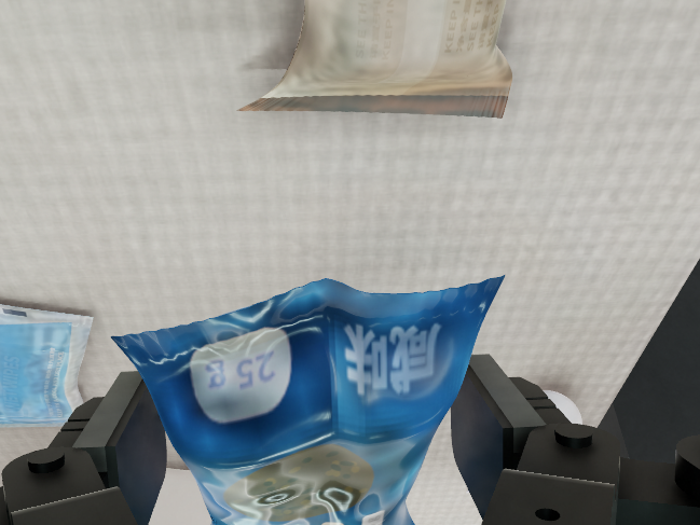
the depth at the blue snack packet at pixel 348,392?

5.0in.

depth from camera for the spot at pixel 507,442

4.7in.

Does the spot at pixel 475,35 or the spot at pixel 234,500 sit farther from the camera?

The spot at pixel 475,35.

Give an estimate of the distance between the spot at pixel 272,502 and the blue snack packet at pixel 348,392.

1.3in.

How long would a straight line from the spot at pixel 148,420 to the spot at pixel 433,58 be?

5.0in.

